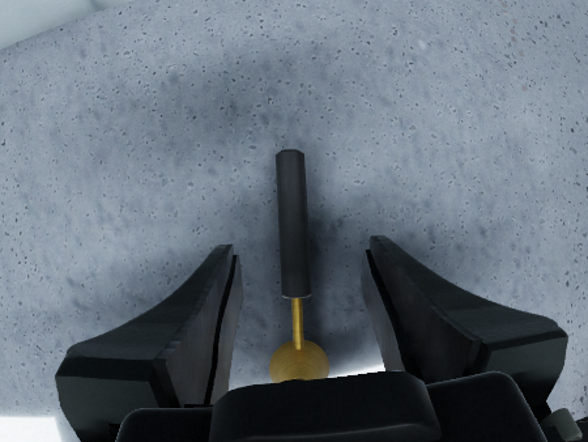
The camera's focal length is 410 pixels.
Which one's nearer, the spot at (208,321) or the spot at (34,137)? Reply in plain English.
That would be the spot at (208,321).
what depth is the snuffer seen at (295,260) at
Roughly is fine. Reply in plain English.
It's roughly 0.15 meters from the lens.
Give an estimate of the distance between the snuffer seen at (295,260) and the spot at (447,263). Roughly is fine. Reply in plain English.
About 0.06 meters.
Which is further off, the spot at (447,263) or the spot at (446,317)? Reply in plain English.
The more distant is the spot at (447,263).
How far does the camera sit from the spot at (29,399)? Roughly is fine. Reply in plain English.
That's 0.15 meters.
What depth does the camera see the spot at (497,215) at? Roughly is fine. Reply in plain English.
Maybe 0.16 meters.
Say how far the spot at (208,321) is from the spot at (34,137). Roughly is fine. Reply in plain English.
Roughly 0.15 meters in a straight line.
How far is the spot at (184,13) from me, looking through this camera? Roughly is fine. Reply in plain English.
0.17 meters, roughly.
